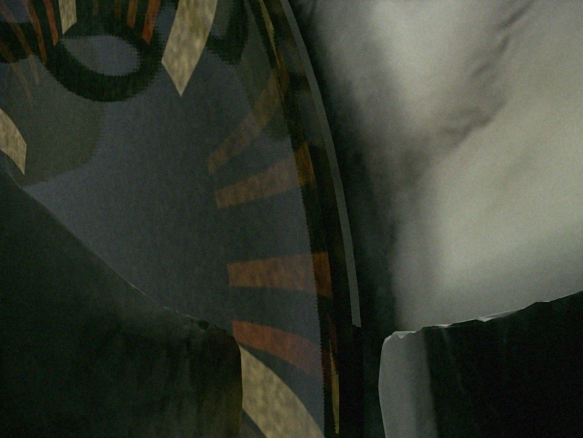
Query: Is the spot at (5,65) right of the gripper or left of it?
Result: left
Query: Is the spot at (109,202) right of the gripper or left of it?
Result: left
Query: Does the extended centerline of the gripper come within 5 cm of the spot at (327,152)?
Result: yep
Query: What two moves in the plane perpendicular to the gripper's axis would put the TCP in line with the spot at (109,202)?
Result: 5.2 cm left and 2.1 cm down
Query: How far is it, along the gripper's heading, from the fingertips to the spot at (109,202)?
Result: 7.7 cm
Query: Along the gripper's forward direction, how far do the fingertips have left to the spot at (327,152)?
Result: 0.7 cm
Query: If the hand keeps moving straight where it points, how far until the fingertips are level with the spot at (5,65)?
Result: 15.2 cm
